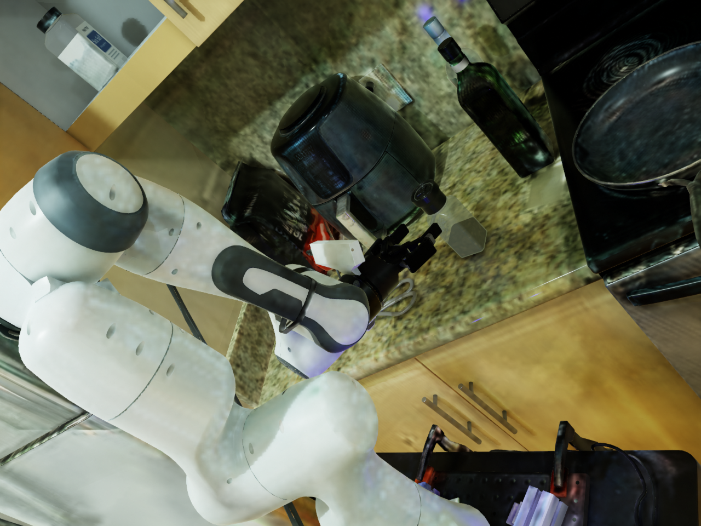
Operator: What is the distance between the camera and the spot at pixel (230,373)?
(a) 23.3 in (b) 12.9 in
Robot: (a)
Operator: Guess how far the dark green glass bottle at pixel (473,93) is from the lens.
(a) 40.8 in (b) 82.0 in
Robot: (a)
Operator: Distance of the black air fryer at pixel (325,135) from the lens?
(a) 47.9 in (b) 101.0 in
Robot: (a)
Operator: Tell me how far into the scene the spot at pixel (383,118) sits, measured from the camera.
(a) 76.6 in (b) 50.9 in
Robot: (b)
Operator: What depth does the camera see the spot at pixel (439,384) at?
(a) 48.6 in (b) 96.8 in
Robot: (a)
